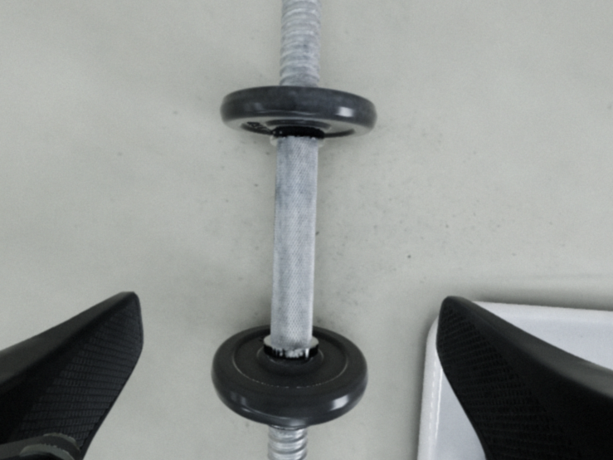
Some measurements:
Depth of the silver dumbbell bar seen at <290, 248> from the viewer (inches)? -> Close to 8.2 inches.
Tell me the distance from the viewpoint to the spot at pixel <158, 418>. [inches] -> 10.4 inches from the camera.
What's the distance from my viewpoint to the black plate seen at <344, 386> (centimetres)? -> 18.9 centimetres or so.
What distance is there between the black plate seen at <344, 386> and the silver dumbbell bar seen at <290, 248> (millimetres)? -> They're about 78 millimetres apart.
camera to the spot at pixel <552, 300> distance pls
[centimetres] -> That's 28.1 centimetres.
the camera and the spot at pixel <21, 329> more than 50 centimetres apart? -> Nope.
